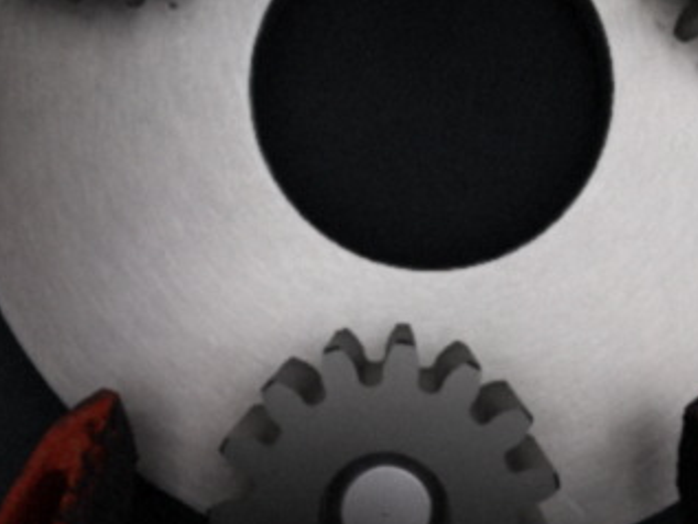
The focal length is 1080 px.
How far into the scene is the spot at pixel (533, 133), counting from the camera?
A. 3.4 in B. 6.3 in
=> B. 6.3 in
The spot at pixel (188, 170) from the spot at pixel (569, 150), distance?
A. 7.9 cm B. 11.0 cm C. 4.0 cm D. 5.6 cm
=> D. 5.6 cm
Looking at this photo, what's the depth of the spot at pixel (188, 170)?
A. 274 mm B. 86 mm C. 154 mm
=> C. 154 mm
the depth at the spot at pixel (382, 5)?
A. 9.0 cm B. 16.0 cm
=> B. 16.0 cm
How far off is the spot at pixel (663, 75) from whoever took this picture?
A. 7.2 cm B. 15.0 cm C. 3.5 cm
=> B. 15.0 cm
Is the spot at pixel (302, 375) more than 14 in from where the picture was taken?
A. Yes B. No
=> B. No
